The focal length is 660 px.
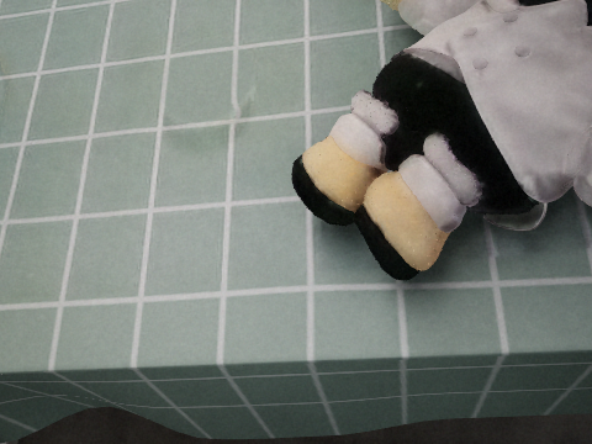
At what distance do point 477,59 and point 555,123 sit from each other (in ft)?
0.115

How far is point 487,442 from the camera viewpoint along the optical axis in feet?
2.969

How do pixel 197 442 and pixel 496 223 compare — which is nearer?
pixel 496 223

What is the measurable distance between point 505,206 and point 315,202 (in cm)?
7.1

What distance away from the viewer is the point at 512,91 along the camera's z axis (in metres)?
0.225

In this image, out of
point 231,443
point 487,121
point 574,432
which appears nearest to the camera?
point 487,121

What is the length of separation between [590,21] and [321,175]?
11.3 centimetres

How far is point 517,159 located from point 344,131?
6.4cm

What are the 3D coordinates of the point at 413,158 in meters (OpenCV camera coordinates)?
(0.042, -0.022, 0.232)

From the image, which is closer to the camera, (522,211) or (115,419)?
(522,211)

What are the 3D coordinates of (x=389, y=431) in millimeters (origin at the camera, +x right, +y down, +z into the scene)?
(133, 298, 939)

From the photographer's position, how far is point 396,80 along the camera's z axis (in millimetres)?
247

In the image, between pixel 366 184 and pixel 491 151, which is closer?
pixel 491 151

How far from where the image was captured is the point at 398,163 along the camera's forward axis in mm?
244

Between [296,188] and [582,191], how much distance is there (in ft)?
0.355

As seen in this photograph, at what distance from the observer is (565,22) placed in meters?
0.237

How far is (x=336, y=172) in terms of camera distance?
249 millimetres

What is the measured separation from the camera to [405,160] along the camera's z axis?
237mm

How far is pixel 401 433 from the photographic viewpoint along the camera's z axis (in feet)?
3.063

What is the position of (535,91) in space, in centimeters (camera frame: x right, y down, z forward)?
(8.3, -4.5, 22.5)

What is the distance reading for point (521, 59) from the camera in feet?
0.753

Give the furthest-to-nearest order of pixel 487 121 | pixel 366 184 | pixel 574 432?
pixel 574 432
pixel 366 184
pixel 487 121
